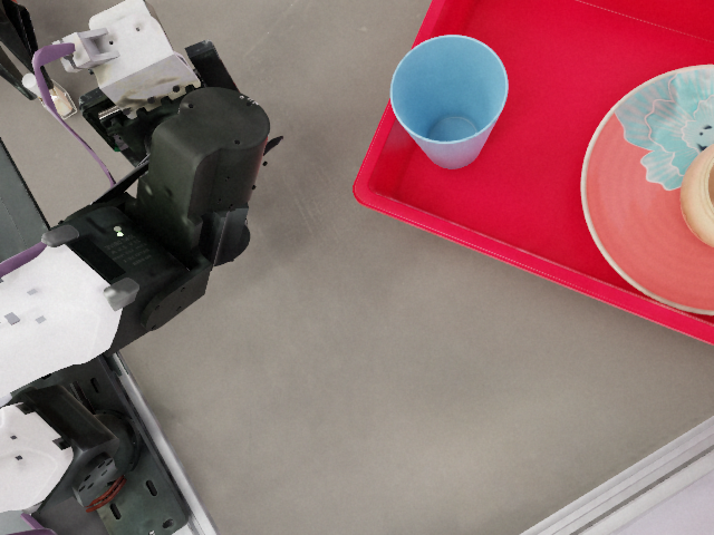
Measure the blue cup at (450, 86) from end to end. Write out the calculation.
Physical size ≈ 9.2 cm
Opposite edges: (420, 146), (474, 39)
Apparent size = √((474 - 420)² + (146 - 39)²) = 120 px
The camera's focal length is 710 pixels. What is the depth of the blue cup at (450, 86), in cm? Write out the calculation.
Distance from the camera = focal length × physical size / apparent size = 710 × 9.2 / 120 = 54.4 cm
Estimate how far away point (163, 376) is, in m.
0.691
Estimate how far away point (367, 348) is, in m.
0.667
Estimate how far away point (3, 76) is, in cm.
66.2
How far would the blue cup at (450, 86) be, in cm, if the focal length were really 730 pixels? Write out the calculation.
Distance from the camera = focal length × physical size / apparent size = 730 × 9.2 / 120 = 56.0 cm
